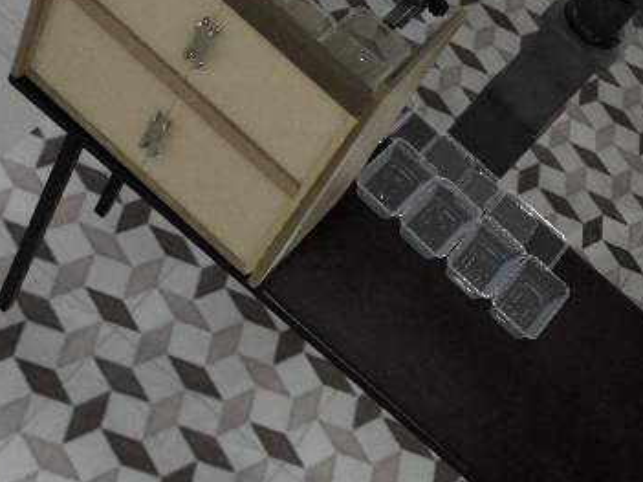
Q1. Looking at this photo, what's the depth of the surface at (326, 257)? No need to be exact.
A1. 2.3 m

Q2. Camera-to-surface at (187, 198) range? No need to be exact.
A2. 2.2 m

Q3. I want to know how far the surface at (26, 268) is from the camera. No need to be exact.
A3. 2.7 m

